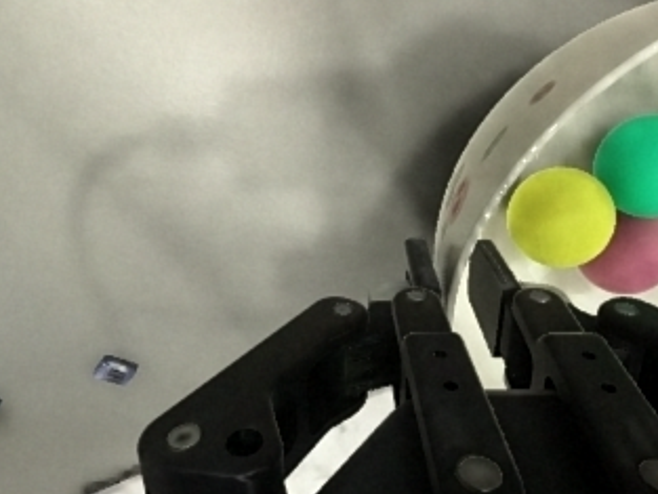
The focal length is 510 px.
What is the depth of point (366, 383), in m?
0.124
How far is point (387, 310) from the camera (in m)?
0.131
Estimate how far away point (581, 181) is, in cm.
18.8
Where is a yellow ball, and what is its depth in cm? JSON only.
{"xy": [539, 223], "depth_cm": 18.8}
